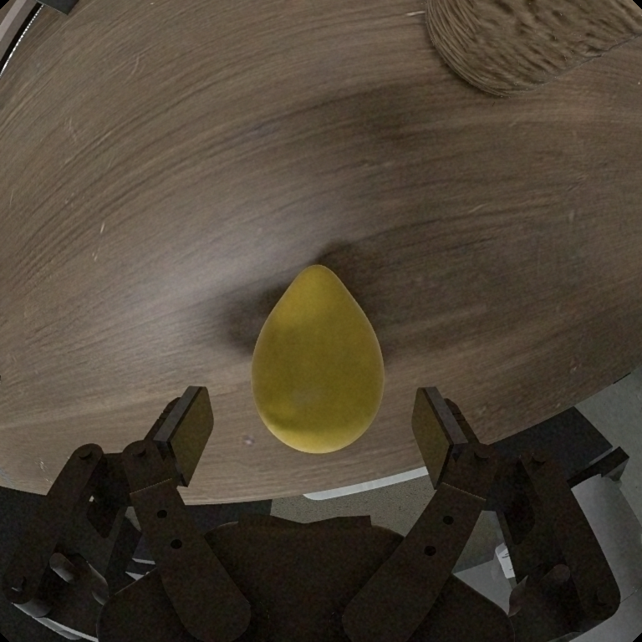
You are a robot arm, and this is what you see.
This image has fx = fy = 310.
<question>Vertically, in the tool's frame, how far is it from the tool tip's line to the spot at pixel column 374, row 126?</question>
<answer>up 11.9cm</answer>
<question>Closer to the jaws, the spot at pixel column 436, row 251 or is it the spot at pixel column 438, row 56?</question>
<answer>the spot at pixel column 436, row 251</answer>
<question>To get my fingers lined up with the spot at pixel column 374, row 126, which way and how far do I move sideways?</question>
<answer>right 2.9cm</answer>
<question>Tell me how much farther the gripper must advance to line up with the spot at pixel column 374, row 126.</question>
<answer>4.1cm</answer>
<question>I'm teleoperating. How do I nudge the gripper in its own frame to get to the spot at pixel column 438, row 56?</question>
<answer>right 6.4cm; up 16.5cm; forward 4.0cm</answer>
